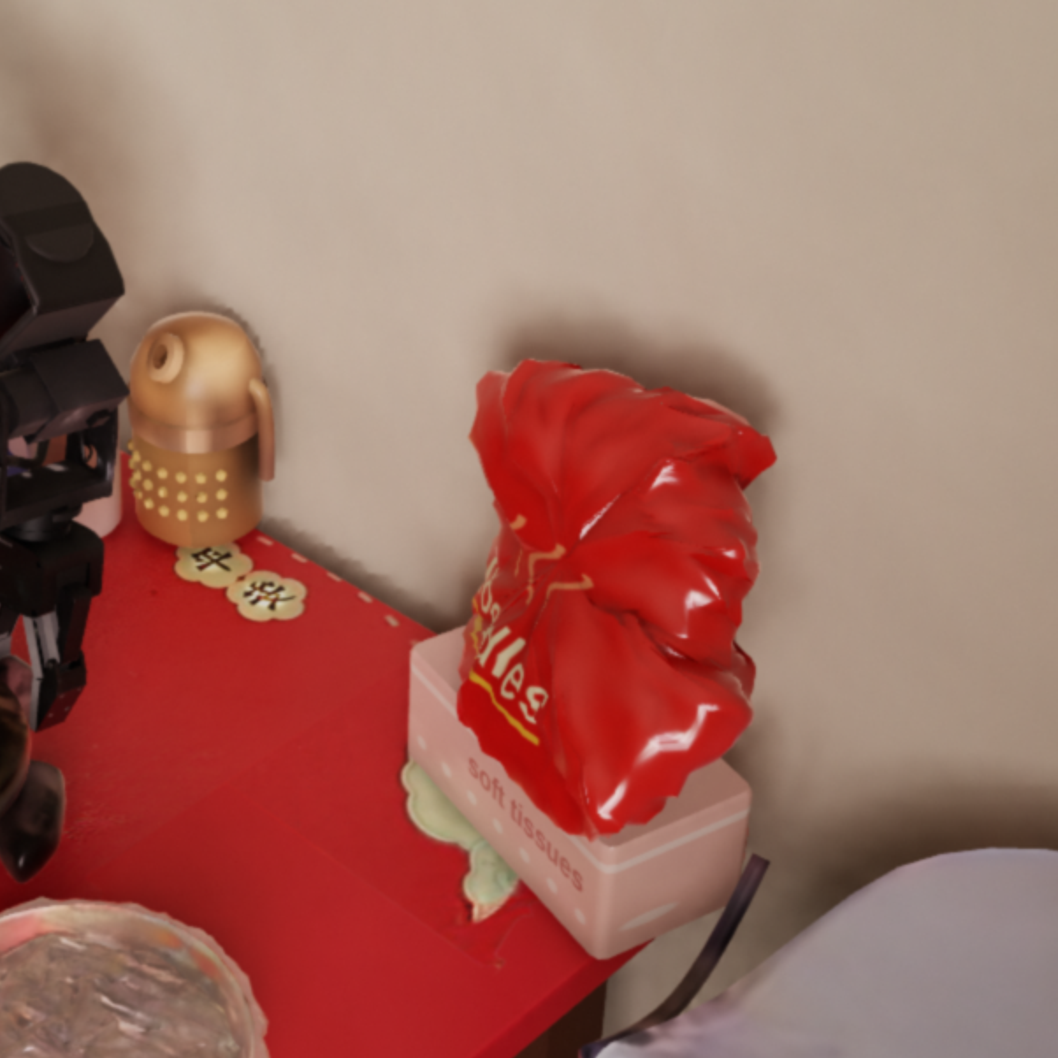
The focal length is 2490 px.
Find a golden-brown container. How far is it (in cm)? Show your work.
Location: (195, 500)
Edges: (134, 488), (263, 488)
Size in the image = 263 - 134 = 129 px
True size ≈ 9.5 cm
Depth = focal length · true size / size in the image = 2490 · 9.5 / 129 = 183.4 cm
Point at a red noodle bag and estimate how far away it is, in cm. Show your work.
Location: (626, 584)
Edges: (587, 837), (628, 376)
Size in the image = √((628 - 587)² + (837 - 376)²) = 463 px
True size ≈ 26.8 cm
Depth = focal length · true size / size in the image = 2490 · 26.8 / 463 = 144.1 cm
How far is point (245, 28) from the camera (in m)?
1.658
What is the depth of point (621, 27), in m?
1.429
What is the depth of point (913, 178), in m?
1.335
